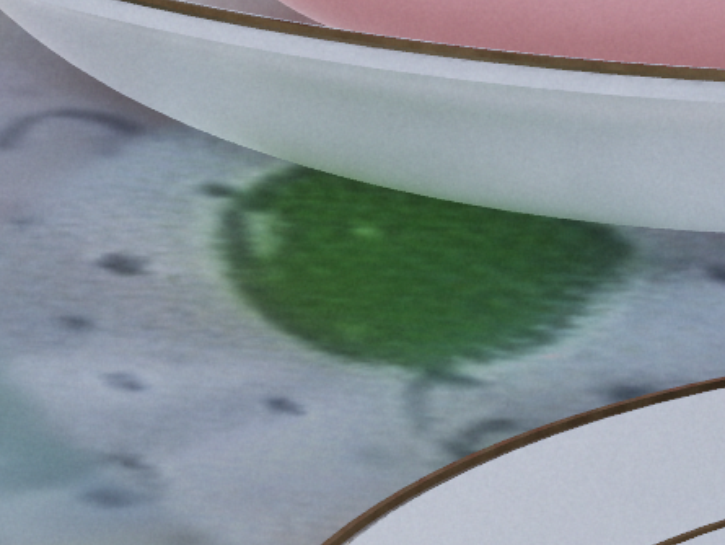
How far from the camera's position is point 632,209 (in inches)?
20.08

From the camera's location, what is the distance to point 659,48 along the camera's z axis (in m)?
0.522

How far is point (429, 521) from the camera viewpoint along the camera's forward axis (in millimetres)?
416

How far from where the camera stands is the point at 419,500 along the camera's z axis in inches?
16.44

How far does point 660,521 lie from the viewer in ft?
1.393

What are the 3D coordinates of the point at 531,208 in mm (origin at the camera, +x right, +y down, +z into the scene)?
(14, -5, 515)

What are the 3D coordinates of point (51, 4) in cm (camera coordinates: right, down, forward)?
(-2.5, -2.1, 48.8)

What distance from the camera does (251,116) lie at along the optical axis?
1.693 feet

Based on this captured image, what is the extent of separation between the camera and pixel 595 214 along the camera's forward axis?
513mm

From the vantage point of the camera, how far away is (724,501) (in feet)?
1.406

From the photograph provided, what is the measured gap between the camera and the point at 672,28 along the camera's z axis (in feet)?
1.707

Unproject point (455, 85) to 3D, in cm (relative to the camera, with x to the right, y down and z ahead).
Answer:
(0.7, -1.4, 47.9)
